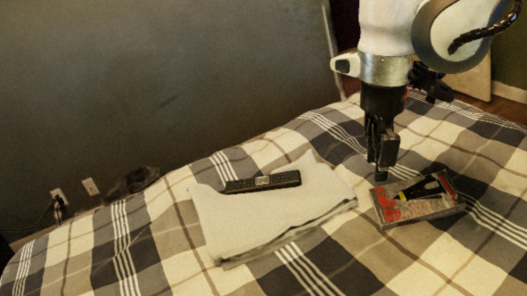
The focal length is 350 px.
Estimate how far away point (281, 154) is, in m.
0.89
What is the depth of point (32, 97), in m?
1.47
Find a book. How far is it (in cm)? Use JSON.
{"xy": [388, 205], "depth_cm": 64.5}
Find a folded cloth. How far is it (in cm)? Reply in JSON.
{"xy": [240, 238], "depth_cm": 61.5}
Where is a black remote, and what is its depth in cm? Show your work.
Position in the image: (267, 182)
Edges: (224, 190), (301, 177)
Apparent span = √((301 − 224)² + (190 − 177)²) = 78 px
Real span ≈ 18.6 cm
Depth = focal length × real span / apparent span = 350 × 18.6 / 78 = 83.5 cm
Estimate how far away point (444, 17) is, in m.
0.37
